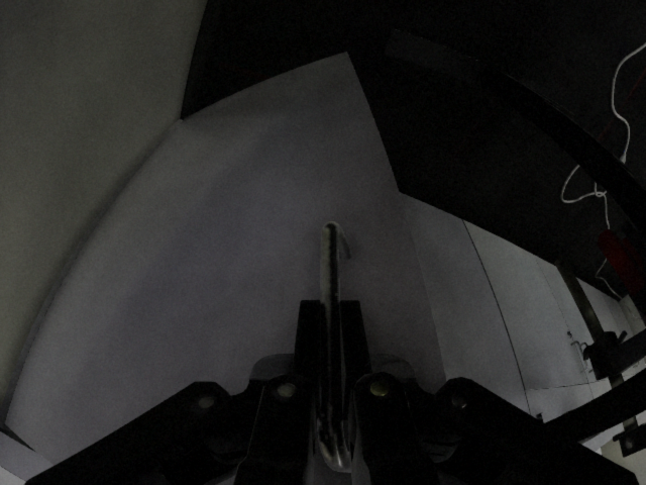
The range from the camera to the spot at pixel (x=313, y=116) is 12.5 in.
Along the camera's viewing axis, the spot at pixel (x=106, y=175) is 14.9 in out.
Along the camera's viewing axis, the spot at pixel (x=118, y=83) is 12.2 in out.
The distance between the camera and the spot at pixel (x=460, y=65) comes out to 22.4 in.
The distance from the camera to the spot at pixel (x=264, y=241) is 7.5 in.
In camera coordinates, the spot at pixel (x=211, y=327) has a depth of 6.1 in.
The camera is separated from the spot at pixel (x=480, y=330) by 22.2 in.
